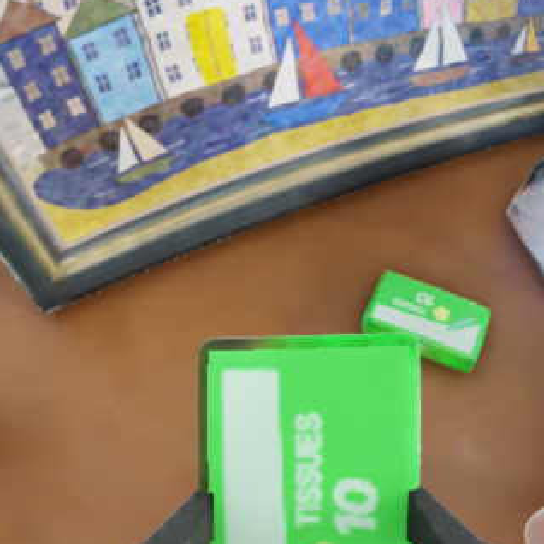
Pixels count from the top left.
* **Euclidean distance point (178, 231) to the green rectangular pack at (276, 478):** 29.5 centimetres
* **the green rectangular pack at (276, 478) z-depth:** 9.4 centimetres
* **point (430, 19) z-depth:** 32.8 centimetres
